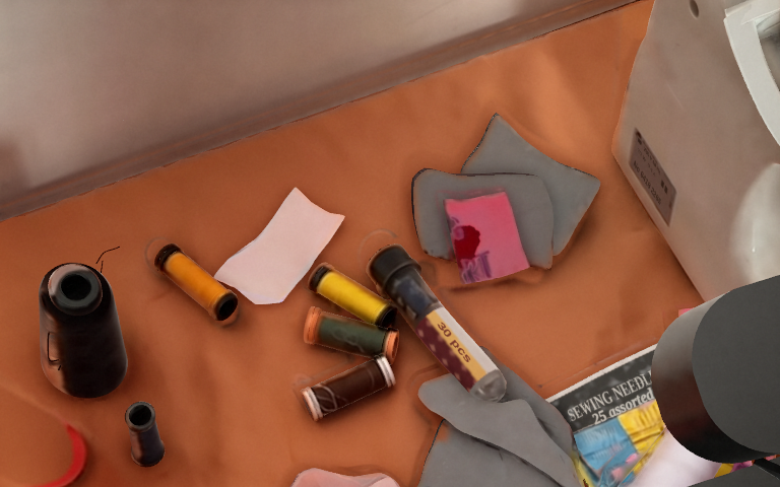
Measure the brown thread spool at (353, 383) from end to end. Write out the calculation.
True size: about 6.0 cm
Endpoints: (305, 406), (390, 367)
Size in the image = sqrt((390 - 305)^2 + (406 - 367)^2) = 94 px
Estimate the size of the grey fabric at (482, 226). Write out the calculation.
True size: about 9.1 cm
Endpoints: (415, 226), (553, 226)
Size in the image = 553 - 415 = 138 px
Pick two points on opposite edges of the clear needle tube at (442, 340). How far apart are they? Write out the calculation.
True size: about 2.5 cm
Endpoints: (430, 351), (459, 326)
Size in the image = sqrt((459 - 430)^2 + (351 - 326)^2) = 38 px
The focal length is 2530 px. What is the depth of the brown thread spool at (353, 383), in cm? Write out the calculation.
Depth = focal length * true size / size in the image = 2530 * 6.0 / 94 = 161.5 cm
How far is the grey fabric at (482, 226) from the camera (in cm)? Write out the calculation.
Depth = focal length * true size / size in the image = 2530 * 9.1 / 138 = 166.8 cm
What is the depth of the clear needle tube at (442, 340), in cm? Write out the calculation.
Depth = focal length * true size / size in the image = 2530 * 2.5 / 38 = 166.4 cm
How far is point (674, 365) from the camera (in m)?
0.65
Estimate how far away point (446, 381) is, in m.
1.61
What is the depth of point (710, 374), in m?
0.64
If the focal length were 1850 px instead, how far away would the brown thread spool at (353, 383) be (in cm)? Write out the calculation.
Depth = focal length * true size / size in the image = 1850 * 6.0 / 94 = 118.1 cm
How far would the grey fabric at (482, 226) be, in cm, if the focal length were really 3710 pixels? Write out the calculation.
Depth = focal length * true size / size in the image = 3710 * 9.1 / 138 = 244.6 cm
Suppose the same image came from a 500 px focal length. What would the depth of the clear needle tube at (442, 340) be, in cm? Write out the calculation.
Depth = focal length * true size / size in the image = 500 * 2.5 / 38 = 32.9 cm
